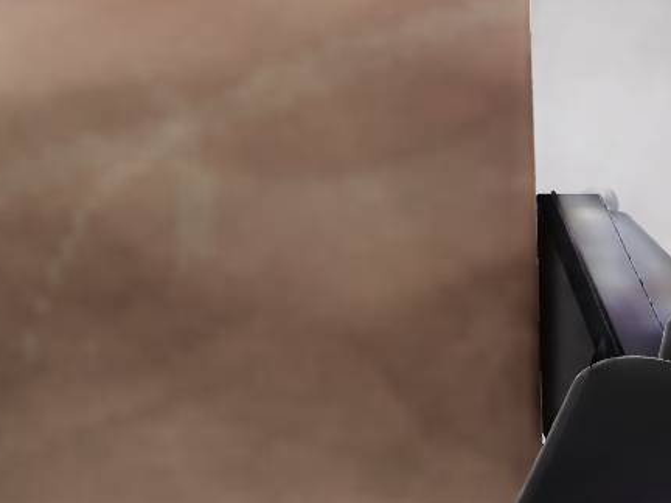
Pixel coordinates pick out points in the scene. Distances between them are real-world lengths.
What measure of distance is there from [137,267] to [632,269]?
1.78 inches

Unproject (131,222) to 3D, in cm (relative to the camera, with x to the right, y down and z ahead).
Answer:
(-1.9, -0.3, 14.0)

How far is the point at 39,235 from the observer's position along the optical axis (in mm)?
139

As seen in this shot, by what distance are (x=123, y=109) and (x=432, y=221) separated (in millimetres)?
31

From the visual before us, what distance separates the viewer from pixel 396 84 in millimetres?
142

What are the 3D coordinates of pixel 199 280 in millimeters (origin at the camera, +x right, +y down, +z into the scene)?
(-13, 3, 140)

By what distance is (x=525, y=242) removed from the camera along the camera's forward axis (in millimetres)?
141

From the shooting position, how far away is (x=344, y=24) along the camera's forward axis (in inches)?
5.58

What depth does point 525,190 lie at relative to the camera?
14.1 centimetres

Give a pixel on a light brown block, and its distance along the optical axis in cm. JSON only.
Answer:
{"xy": [139, 211], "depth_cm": 14.0}

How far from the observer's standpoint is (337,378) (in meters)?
0.139

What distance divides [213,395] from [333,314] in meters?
0.013

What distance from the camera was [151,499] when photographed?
0.138 m

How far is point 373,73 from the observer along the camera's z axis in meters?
0.142
